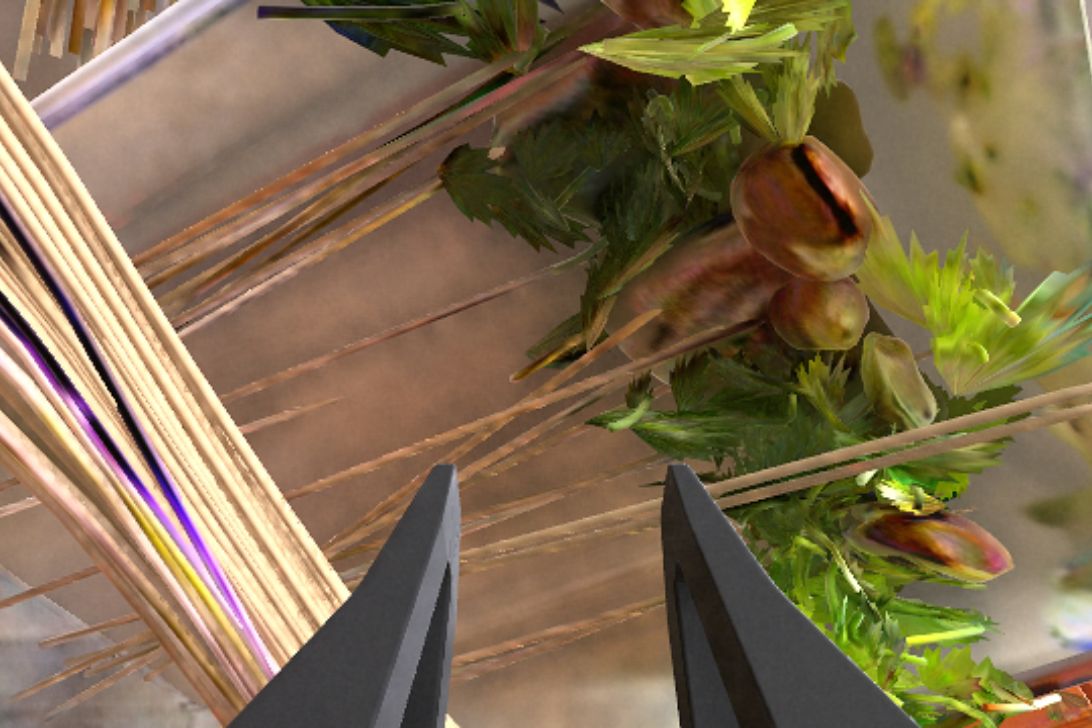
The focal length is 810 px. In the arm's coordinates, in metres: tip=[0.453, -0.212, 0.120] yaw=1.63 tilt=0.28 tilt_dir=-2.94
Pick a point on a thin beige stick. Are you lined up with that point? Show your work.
Thin beige stick: pixel (21, 55)
Spot straight below the gripper: (569, 260)
Offset right in the picture: about -0.124 m
Offset up in the picture: about 0.059 m
Picture right, in the arm's axes = (cos(yaw), sin(yaw)) = (cos(1.63), sin(1.63)) = (-0.059, 0.998)
Picture up, in the arm's axes = (-sin(yaw), cos(yaw)) = (-0.998, -0.059)
Move = offset right * picture right + offset up * picture up = -0.124 * (-0.059, 0.998) + 0.059 * (-0.998, -0.059) = (-0.052, -0.127) m
New position = tip + move = (0.453, -0.212) + (-0.052, -0.127) = (0.401, -0.339) m
Distance to move = sqrt((-0.052)^2 + (-0.127)^2) = 0.137 m
Lined up (within 0.02 m)? 0.137 >= 0.02, so no
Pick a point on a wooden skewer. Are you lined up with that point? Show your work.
Wooden skewer: pixel (925, 449)
Spot straight below the gripper: (569, 260)
Offset right in the picture: about 0.083 m
Offset up in the picture: about -0.023 m
Picture right, in the arm's axes = (cos(yaw), sin(yaw)) = (cos(1.63), sin(1.63)) = (-0.059, 0.998)
Picture up, in the arm's axes = (-sin(yaw), cos(yaw)) = (-0.998, -0.059)
Move = offset right * picture right + offset up * picture up = 0.083 * (-0.059, 0.998) + (-0.023) * (-0.998, -0.059) = (0.018, 0.084) m
New position = tip + move = (0.453, -0.212) + (0.018, 0.084) = (0.471, -0.128) m
Distance to move = sqrt(0.018^2 + 0.084^2) = 0.086 m
Lined up (within 0.02 m)? 0.086 >= 0.02, so no
